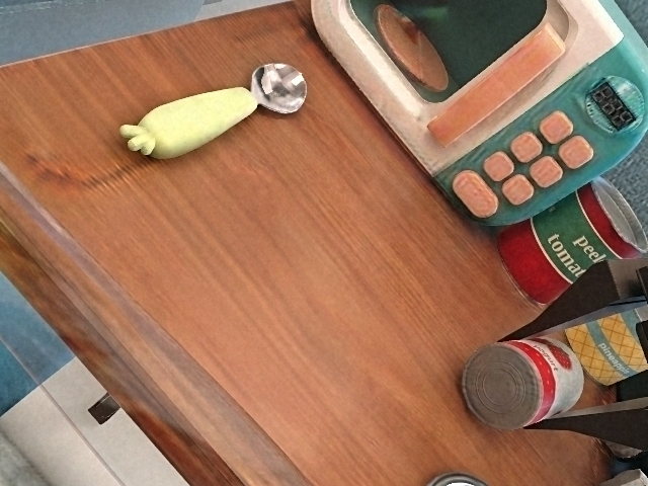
Q1. Which is the closer of the two, pixel x=334, y=225 or pixel x=496, y=339? Return JSON.
A1. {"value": "pixel x=334, y=225"}

Q2. Let me know the depth of pixel x=583, y=62. I need it in cm. Return JSON.
A2. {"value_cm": 41.2}

Q3. Compute the depth of pixel x=352, y=354 in camera coordinates. I need it in cm. Return JSON.
A3. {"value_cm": 32.3}

